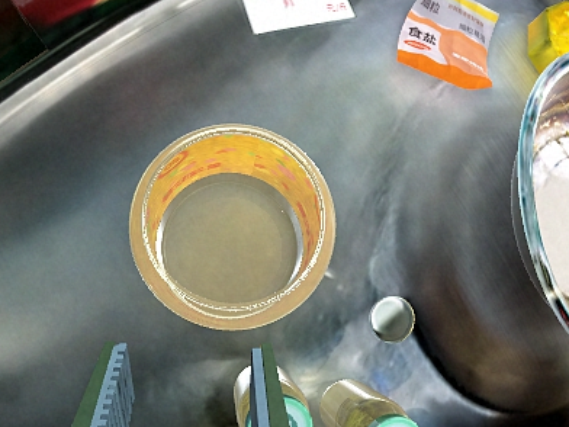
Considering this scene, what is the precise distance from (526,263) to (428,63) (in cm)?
26.4

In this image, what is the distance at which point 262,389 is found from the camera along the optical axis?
128mm

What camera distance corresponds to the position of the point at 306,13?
1.903 ft

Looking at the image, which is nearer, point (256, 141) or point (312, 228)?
point (256, 141)

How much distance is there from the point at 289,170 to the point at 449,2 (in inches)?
14.86

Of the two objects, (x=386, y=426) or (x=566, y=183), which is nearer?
(x=386, y=426)

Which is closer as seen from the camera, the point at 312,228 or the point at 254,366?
the point at 254,366

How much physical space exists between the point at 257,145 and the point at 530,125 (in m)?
0.30

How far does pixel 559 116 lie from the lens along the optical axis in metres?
0.60

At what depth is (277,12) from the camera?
0.57 metres

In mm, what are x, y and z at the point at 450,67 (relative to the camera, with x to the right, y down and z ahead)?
(209, -182, 557)

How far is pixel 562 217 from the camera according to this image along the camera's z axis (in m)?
0.58

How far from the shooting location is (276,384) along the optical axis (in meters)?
0.13

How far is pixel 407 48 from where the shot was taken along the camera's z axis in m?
0.56

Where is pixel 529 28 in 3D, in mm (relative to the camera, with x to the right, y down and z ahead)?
(372, -280, 627)

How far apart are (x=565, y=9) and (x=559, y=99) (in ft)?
0.50

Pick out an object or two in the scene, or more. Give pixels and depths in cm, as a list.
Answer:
- clear plastic tub [230,247]: 51.3 cm

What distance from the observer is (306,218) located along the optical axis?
439mm
